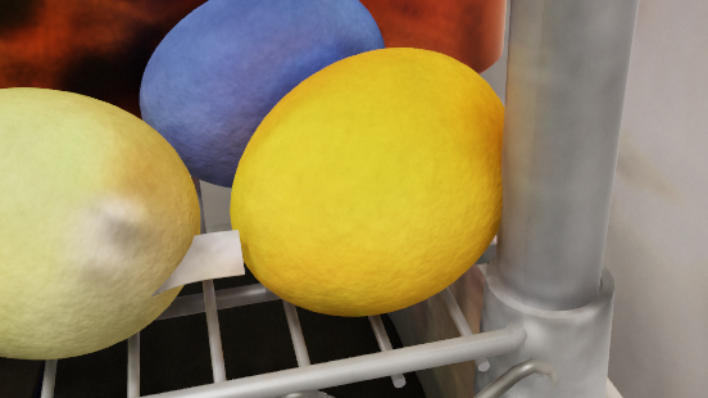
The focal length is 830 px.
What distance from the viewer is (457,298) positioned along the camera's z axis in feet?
1.553

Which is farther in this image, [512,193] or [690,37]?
[690,37]

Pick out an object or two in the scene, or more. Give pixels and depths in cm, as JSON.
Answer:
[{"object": "yellow-orange ball", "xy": [330, 199], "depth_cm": 17.5}]

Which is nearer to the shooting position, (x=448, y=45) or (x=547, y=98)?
(x=547, y=98)

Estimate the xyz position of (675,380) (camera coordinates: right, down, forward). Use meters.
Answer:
(0.114, 0.064, 0.298)

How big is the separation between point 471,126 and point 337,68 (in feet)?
0.119

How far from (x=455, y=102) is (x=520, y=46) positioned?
0.079ft

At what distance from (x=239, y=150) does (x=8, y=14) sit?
75 millimetres

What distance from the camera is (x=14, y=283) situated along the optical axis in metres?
0.166

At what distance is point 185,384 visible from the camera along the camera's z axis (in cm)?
59.9

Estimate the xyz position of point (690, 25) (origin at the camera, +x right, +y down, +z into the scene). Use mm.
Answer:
(102, -53, 255)

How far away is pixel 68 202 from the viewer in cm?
16.7

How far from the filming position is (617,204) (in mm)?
317

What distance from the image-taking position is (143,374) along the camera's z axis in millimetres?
615

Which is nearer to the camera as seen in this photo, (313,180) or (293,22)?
(313,180)

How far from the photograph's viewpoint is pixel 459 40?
0.988 feet

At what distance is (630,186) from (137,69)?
17.9cm

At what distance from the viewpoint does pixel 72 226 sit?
16.6 centimetres
